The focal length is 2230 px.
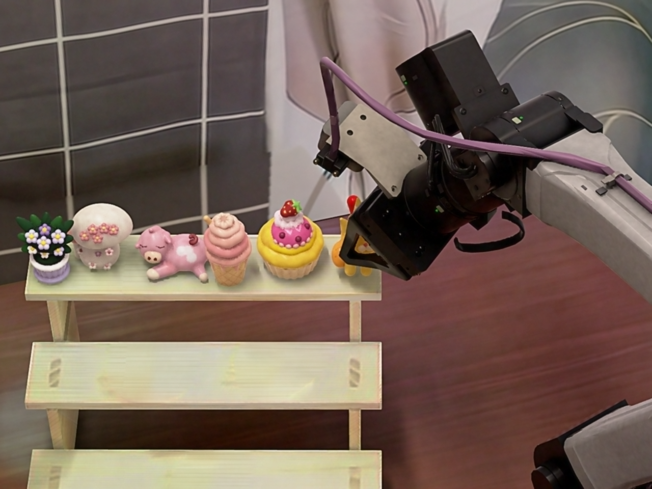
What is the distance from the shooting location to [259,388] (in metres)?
1.833

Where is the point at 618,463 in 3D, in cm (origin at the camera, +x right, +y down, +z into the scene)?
(21.3, 16.0, 163.0)

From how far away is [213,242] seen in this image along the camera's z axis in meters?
1.792

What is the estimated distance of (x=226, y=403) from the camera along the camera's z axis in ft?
5.984

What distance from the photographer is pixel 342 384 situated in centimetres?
183.4

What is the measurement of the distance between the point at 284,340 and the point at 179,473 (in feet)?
0.692

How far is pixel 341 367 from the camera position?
72.72 inches

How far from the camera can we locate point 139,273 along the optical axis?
184.2cm

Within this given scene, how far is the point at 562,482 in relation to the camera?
5.560 feet

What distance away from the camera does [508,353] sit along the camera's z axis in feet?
6.551

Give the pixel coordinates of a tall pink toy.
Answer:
(226,261)

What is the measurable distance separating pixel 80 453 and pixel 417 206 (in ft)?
1.257

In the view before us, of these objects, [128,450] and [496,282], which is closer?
[128,450]

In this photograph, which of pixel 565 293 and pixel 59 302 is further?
pixel 565 293

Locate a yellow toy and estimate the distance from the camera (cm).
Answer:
(293, 242), 180.8 cm

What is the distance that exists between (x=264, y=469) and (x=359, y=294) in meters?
0.168

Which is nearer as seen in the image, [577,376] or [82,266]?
[82,266]

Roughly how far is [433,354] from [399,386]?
4.8cm

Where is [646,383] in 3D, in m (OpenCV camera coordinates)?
(0.282, 0.123, 1.970)
